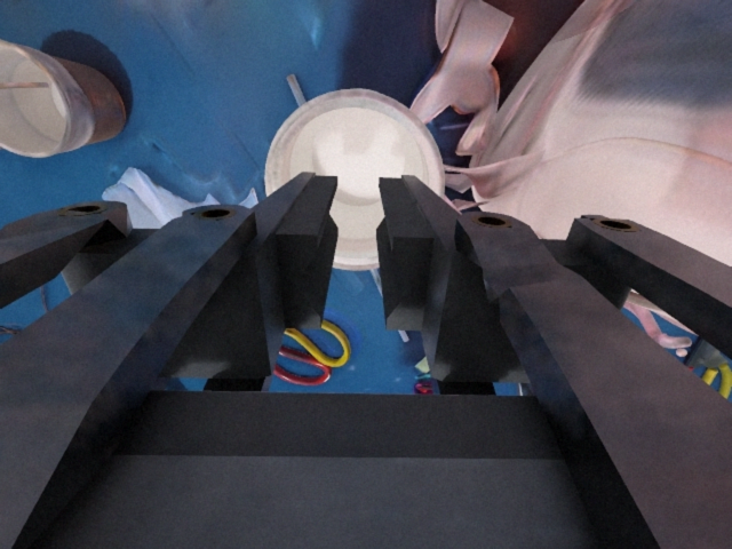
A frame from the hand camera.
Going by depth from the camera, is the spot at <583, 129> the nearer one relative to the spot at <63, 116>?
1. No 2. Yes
2
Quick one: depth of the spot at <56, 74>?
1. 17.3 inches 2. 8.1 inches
2
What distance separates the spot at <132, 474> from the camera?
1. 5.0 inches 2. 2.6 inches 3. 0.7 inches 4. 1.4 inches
3
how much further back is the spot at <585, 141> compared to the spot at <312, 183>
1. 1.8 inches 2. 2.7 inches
2
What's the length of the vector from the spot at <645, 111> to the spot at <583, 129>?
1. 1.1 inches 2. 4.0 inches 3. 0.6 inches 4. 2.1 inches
1
